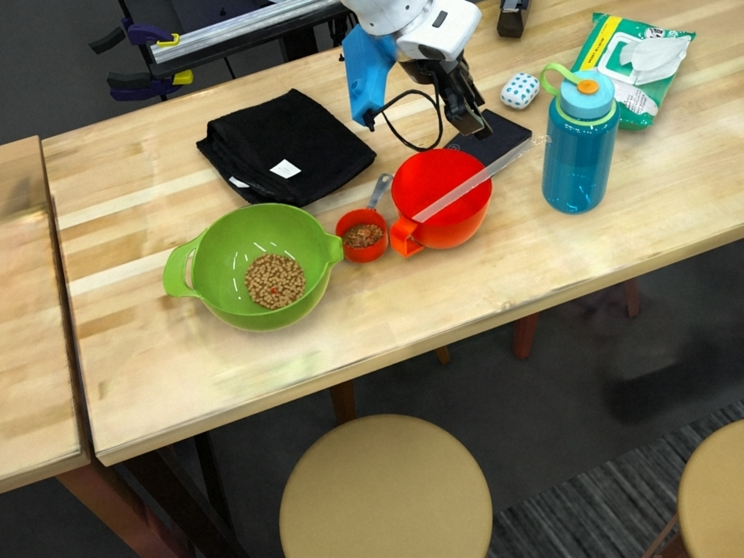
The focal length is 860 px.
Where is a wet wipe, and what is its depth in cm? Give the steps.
Pixel: (661, 49)
Edges: (619, 54), (677, 54)
Size in the image = 677 − 619 = 58 px
Real size ≈ 8.8 cm
Depth = focal length × real size / size in the image = 860 × 8.8 / 58 = 130.5 cm
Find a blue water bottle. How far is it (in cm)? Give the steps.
Pixel: (572, 158)
Edges: (551, 139), (615, 138)
Size in the image = √((615 − 551)² + (139 − 138)²) = 64 px
Real size ≈ 8.2 cm
Depth = focal length × real size / size in the image = 860 × 8.2 / 64 = 110.2 cm
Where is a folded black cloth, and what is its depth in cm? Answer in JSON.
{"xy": [269, 166], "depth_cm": 131.7}
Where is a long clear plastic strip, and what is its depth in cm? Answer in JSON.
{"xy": [504, 161], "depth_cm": 116.9}
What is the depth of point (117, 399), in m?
1.153
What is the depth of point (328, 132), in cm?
134.3
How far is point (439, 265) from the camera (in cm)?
122.1
